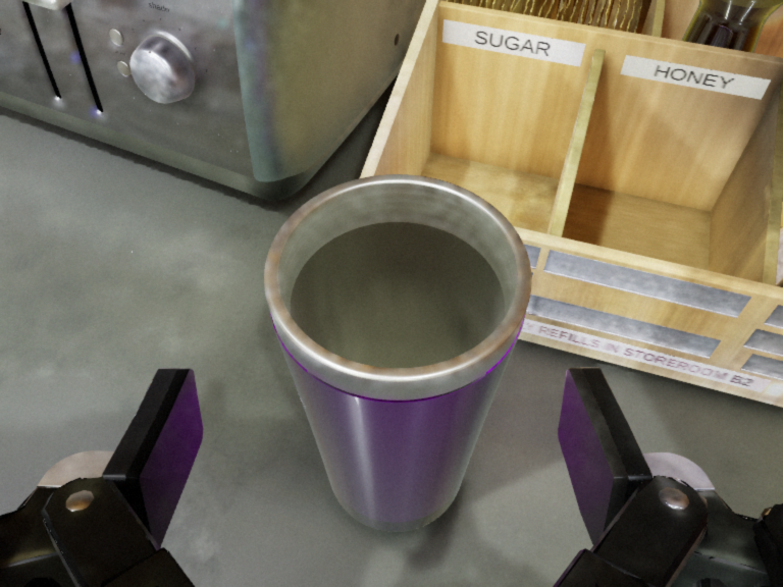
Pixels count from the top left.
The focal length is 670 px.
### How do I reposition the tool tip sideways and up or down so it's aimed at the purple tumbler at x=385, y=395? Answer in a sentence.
In the wrist camera view, aligning the jaws with the purple tumbler at x=385, y=395 takes a move of 0.0 inches right and 0.7 inches down.

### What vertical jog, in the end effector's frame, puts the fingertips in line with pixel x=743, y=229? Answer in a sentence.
In the gripper's own frame, the vertical correction needed to align with pixel x=743, y=229 is 1.5 inches down.

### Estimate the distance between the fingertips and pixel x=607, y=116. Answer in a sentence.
Pixel x=607, y=116 is located 11.5 inches from the end effector's fingertips.

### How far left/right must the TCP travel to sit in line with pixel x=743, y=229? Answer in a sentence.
Seen from the wrist camera, pixel x=743, y=229 is offset from the fingertips by 7.4 inches right.

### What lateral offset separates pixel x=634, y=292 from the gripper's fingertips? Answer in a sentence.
The lateral move that lines the hand up with pixel x=634, y=292 is 4.6 inches right.

